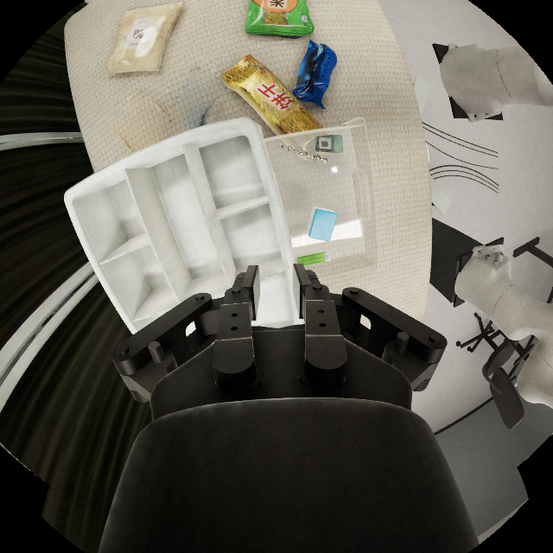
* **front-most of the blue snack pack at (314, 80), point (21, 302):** the blue snack pack at (314, 80)
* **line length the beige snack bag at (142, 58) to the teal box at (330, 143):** 0.339 m
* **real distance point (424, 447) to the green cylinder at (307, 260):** 0.316 m
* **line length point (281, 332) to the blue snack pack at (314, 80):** 0.343 m
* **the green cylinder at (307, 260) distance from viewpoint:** 0.335 m
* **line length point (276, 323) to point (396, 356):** 0.179 m
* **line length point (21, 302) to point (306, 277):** 0.612 m
